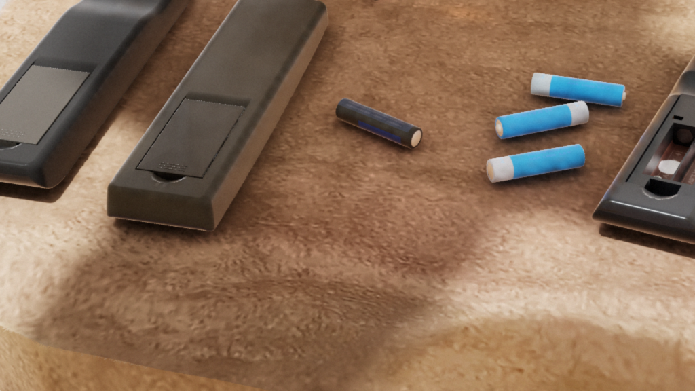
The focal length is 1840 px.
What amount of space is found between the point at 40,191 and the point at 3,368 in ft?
0.277

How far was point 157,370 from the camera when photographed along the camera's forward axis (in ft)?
2.326

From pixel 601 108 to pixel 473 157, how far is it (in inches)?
3.03

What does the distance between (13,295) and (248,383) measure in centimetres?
11.8

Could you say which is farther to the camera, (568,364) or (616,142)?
(616,142)

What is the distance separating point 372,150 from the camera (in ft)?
2.737

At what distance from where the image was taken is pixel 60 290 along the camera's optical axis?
2.466 feet

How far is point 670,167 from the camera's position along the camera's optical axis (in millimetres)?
802

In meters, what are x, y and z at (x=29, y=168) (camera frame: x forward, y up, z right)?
(0.783, 0.011, -0.135)

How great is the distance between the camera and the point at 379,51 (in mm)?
912

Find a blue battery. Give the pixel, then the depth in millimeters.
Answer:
[573, 85], 865 millimeters

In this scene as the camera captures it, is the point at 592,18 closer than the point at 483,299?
No

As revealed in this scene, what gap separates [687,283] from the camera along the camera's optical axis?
74.9 centimetres

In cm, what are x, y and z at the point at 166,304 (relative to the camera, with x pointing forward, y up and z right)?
(73.7, -4.4, -7.2)

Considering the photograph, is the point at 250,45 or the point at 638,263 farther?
the point at 250,45

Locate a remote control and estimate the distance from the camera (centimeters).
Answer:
(234, 66), 86.1 centimeters

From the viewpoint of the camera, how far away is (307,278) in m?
0.751

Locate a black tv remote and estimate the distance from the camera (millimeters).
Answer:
(105, 46), 870 millimeters

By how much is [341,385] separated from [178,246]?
114 millimetres

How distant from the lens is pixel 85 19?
2.928 ft
